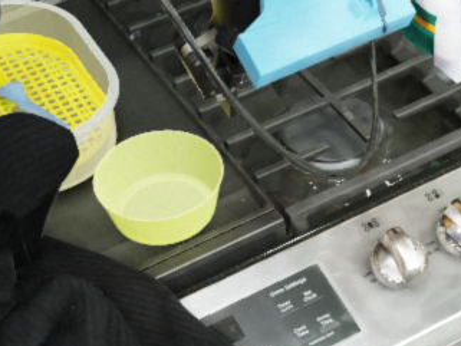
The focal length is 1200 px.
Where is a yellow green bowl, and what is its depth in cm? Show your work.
Pixel: (187, 170)
Endpoints: (93, 188), (219, 188)
Span in pixels = 219 - 93 = 126 px
True span ≈ 11.8 cm
Distance from the camera = focal length × true span / span in pixels = 1200 × 11.8 / 126 = 112.4 cm
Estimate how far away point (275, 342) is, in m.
1.052
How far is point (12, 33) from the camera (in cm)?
127.7
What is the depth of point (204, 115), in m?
1.219
